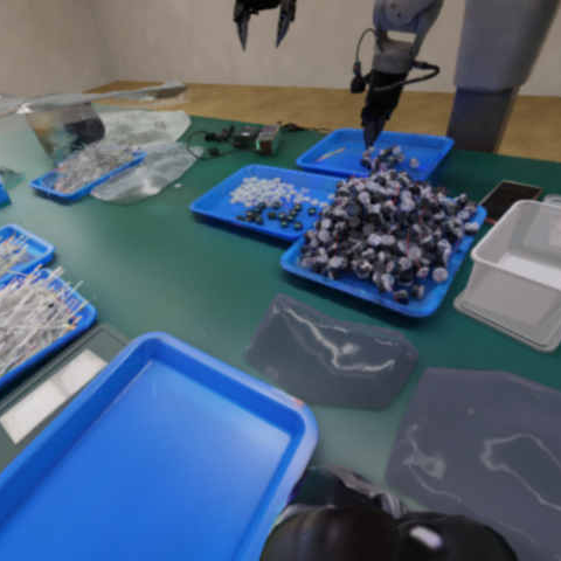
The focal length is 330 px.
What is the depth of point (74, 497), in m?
0.380
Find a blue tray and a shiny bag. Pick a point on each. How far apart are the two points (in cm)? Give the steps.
Blue tray: pixel (219, 208), depth ≈ 81.8 cm
Shiny bag: pixel (305, 355), depth ≈ 44.7 cm
Gap across the image ≈ 32.0 cm
Depth gap = 81.8 − 44.7 = 37.1 cm
Straight-line distance = √(gap across the image² + depth gap²) = √(32.0² + 37.1²) = 49.0 cm
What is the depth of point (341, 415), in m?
0.402
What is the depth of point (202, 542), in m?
0.330
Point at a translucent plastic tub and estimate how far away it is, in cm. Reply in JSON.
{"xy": [546, 264], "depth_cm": 51.6}
